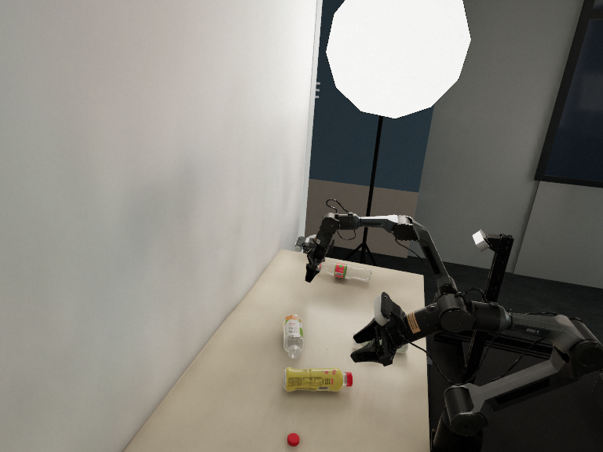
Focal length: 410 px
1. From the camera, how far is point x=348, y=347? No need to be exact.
It's roughly 1.4 m from the lens.
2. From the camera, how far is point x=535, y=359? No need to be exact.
It's roughly 1.4 m from the lens.
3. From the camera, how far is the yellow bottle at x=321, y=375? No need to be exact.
It's roughly 1.2 m from the lens.
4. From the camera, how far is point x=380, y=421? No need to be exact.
It's roughly 1.1 m from the lens.
